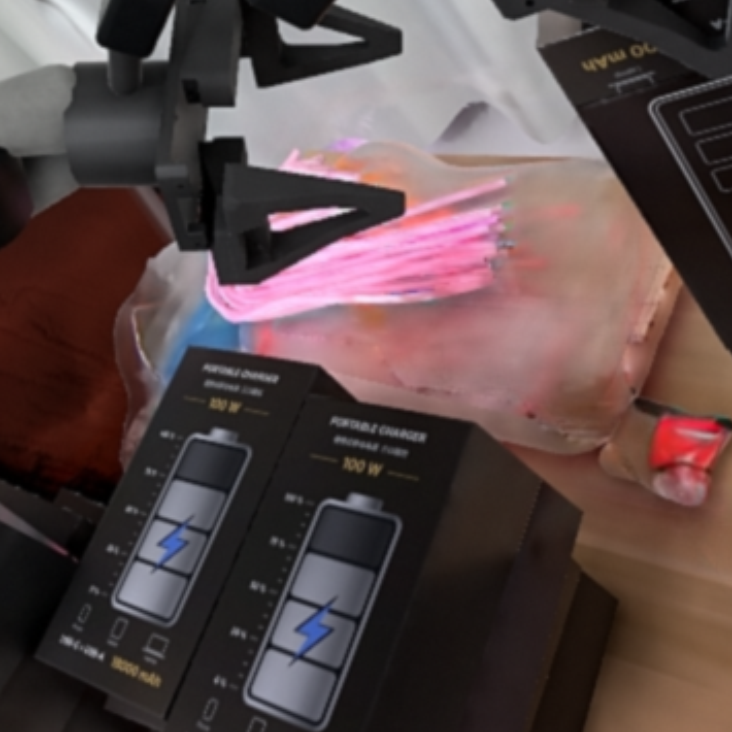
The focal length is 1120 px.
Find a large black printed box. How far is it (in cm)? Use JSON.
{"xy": [388, 631], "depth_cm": 46.4}
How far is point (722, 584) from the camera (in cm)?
64.8
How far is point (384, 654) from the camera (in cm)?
46.0
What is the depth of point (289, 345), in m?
0.846
